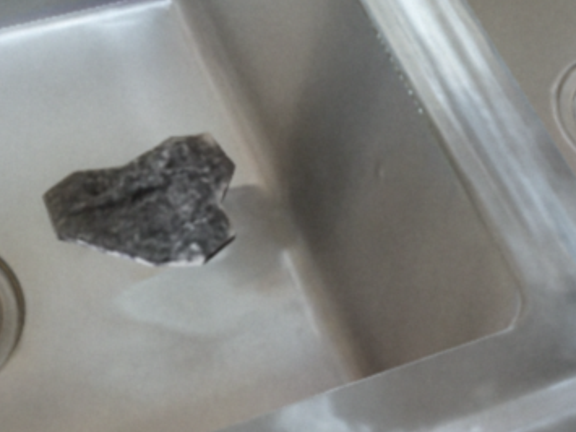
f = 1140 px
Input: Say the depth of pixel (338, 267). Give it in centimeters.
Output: 70.6 centimetres
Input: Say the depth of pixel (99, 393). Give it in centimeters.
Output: 70.5 centimetres
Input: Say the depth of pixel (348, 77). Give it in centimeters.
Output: 61.7 centimetres
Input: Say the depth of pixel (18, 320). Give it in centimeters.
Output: 73.7 centimetres
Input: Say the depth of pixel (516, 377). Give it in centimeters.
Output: 48.3 centimetres
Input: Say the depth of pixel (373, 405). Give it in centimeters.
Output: 46.7 centimetres
